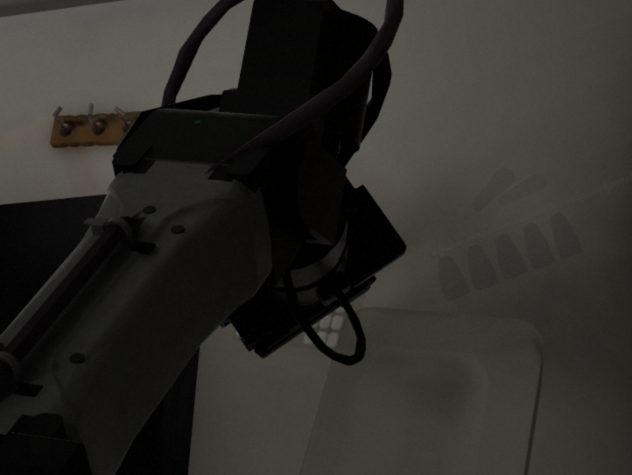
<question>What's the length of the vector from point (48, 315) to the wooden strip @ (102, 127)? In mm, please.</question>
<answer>Looks like 576 millimeters.</answer>
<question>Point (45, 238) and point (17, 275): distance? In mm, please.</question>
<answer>It comes to 31 millimeters.</answer>
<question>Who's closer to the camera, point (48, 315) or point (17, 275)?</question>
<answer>That would be point (48, 315).</answer>
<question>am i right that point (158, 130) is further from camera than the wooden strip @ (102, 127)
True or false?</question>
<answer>False.</answer>
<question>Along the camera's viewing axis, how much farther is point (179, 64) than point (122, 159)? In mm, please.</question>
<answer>164 millimeters more distance.</answer>
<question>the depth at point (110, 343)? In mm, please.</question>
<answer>616 millimeters from the camera.</answer>
